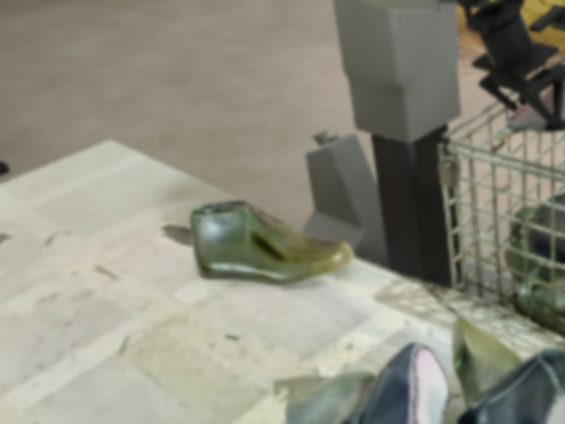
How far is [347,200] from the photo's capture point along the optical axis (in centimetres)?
210.0

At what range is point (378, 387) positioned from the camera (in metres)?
1.123

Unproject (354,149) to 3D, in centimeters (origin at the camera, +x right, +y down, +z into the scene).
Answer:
(16.4, -14.1, 210.4)

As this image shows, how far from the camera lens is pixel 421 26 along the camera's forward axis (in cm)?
173.1

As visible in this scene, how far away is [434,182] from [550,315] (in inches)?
23.02

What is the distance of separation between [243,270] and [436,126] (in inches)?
20.47

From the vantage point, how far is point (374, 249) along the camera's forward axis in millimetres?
2113

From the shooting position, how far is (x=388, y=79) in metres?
1.748

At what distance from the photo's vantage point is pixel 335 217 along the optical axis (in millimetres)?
2163

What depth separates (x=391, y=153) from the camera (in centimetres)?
188.2

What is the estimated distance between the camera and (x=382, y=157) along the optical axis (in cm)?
191.2

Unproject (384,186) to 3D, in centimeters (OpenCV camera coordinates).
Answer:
(21.3, -5.3, 194.8)
